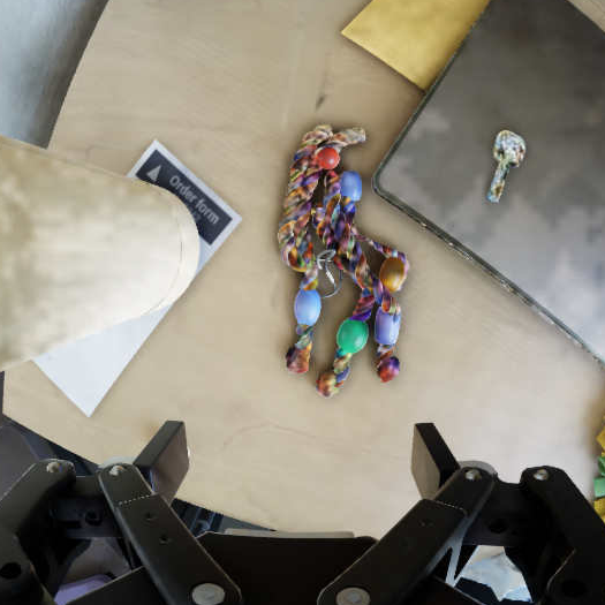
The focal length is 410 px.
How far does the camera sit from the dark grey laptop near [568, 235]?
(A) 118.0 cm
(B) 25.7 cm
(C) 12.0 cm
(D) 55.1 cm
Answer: B
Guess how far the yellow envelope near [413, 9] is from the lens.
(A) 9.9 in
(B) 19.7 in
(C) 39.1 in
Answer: A
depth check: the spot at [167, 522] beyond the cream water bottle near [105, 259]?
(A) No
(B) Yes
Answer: A
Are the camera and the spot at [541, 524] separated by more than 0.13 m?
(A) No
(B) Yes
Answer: A
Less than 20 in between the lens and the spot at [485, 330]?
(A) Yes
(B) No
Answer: A
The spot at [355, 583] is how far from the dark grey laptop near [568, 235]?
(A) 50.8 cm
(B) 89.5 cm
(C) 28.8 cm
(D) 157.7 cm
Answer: C
